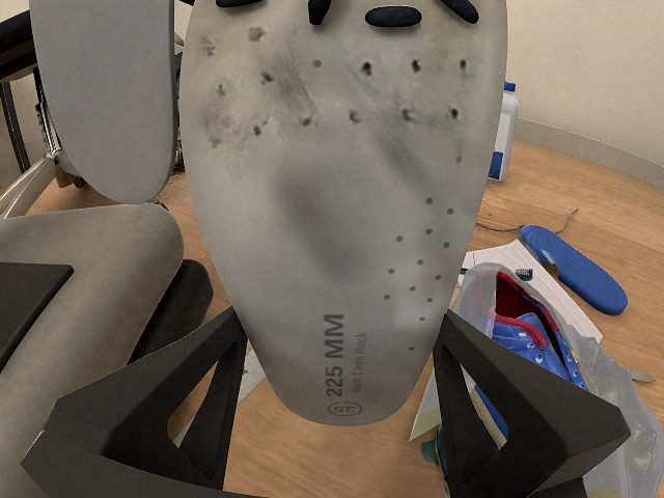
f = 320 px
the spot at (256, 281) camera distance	96 millimetres
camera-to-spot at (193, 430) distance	85 millimetres
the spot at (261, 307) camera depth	101 millimetres
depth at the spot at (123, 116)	77 millimetres
